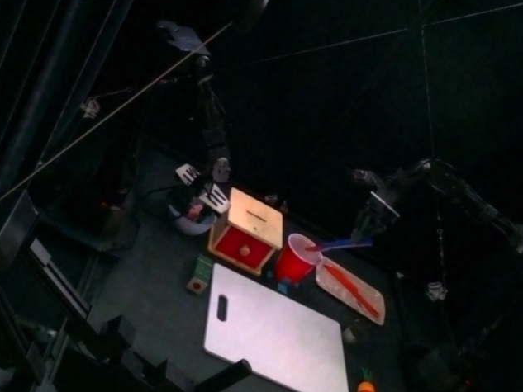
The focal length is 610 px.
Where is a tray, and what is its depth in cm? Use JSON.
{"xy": [347, 295], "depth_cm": 164.9}
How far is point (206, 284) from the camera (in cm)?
131.7
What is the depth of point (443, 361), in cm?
145.0
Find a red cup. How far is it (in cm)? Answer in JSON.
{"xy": [289, 270], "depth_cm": 149.0}
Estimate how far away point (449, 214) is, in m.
1.764
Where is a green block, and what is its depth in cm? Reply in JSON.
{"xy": [197, 286], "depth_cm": 132.3}
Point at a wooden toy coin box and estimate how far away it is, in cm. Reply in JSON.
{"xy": [229, 234], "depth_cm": 144.4}
